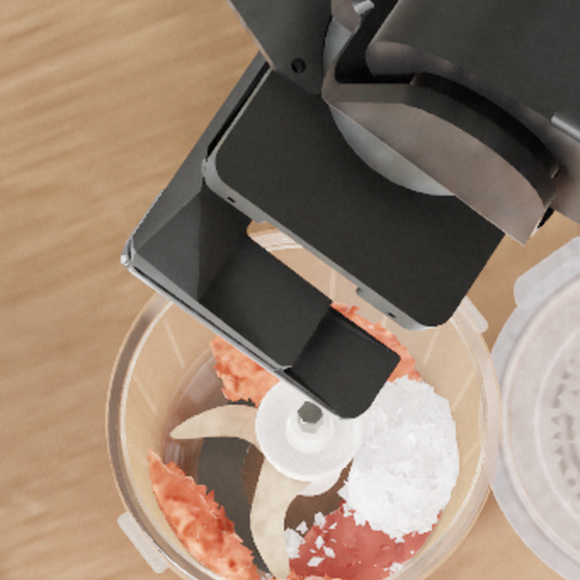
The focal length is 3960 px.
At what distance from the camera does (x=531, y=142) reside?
79.7cm

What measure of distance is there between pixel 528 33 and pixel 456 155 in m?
0.035

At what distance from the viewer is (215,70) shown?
110.8 cm

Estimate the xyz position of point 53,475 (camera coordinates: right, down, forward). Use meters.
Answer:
(-0.064, 0.050, 1.078)

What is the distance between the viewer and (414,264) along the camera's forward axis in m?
0.889

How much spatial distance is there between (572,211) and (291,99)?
0.087m

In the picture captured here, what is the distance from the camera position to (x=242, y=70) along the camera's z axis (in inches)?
43.61

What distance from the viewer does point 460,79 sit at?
2.599 feet

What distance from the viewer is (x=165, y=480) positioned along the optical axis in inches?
40.83

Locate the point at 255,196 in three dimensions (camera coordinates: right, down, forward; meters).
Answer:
(-0.008, -0.021, 0.881)

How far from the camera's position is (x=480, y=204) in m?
0.830

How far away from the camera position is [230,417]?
106.8 cm
